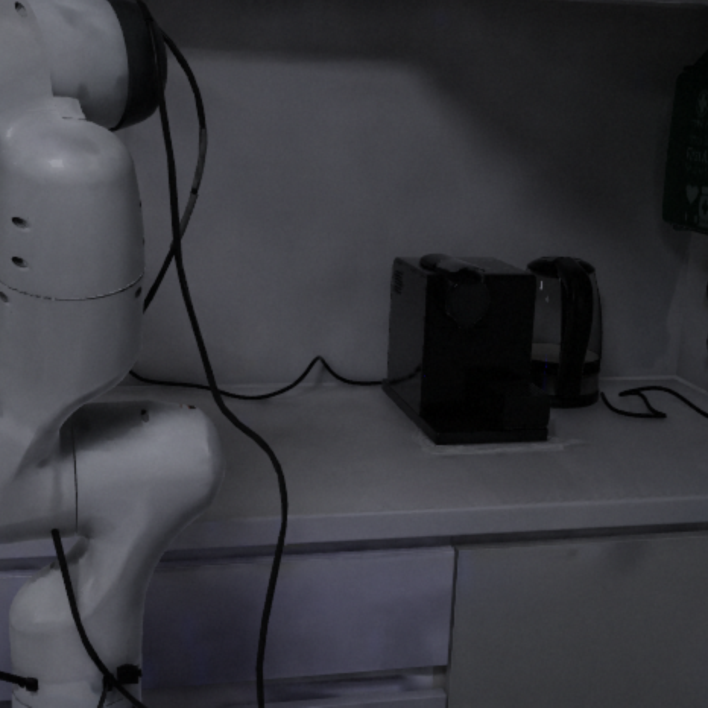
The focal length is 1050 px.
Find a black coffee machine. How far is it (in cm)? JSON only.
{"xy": [458, 385], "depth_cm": 159.4}
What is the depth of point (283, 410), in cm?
167.4
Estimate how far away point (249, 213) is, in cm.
174.0
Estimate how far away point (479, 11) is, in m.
1.744
